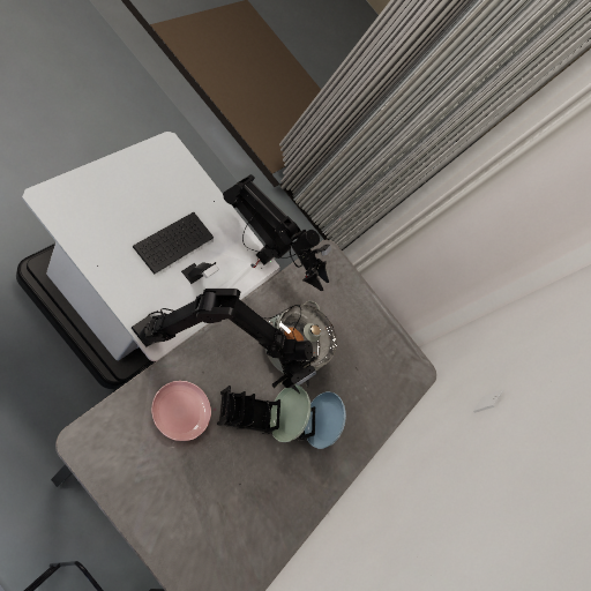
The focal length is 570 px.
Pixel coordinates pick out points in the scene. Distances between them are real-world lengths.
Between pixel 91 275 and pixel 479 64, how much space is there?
1778 mm

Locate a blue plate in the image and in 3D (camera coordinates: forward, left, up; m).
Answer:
(329, 404), at (2.023, -0.121, -0.386)

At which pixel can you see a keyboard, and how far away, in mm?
(191,232), 2128 mm

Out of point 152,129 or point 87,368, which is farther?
point 152,129

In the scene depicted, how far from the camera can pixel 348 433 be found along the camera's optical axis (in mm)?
2135

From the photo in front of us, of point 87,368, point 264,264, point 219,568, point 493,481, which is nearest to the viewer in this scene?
point 493,481

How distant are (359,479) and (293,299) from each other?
720mm

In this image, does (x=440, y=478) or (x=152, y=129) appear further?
(x=152, y=129)

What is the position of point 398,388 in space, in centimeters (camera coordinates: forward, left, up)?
(233.8, -42.3, -38.1)

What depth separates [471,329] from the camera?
2789 mm

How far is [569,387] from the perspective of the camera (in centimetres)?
155.5

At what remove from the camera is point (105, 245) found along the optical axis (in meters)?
1.96

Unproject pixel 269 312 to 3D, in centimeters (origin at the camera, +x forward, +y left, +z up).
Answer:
(218.7, 9.9, -6.4)

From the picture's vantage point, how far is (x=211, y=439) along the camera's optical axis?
187.6 centimetres

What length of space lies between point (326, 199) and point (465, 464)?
2.07 m

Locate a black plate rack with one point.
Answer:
(248, 409)

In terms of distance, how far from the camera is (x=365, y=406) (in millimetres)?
2221

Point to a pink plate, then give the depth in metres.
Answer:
[181,409], 1.864 metres

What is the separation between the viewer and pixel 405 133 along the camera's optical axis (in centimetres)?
277.3

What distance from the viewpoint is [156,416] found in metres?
1.81

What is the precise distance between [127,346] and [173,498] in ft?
2.45
